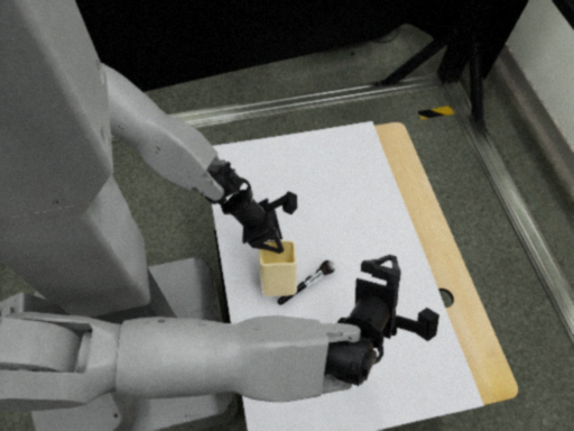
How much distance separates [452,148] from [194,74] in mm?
1242

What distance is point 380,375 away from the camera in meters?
1.049

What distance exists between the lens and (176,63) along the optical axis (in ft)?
7.177

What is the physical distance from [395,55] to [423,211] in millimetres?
1419

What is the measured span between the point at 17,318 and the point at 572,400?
67.64 inches

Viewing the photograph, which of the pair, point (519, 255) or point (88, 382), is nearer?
point (88, 382)

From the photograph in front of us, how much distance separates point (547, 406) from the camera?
1.606 meters

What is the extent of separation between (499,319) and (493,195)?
1.776 ft

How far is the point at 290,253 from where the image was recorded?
112.1 centimetres

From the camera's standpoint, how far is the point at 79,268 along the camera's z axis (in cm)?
79.3

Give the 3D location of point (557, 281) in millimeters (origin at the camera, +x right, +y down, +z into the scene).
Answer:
(1005, 244, 1790)

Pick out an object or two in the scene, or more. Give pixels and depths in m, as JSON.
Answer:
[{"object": "cream yellow square cup", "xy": [271, 275], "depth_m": 1.060}]

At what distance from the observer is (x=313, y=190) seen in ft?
4.230

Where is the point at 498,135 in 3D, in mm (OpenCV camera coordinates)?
(960, -364, 2190)

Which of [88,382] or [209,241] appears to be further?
[209,241]

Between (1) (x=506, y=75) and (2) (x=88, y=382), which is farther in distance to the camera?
(1) (x=506, y=75)

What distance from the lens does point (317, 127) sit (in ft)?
7.222

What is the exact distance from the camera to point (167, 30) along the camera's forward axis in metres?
2.006
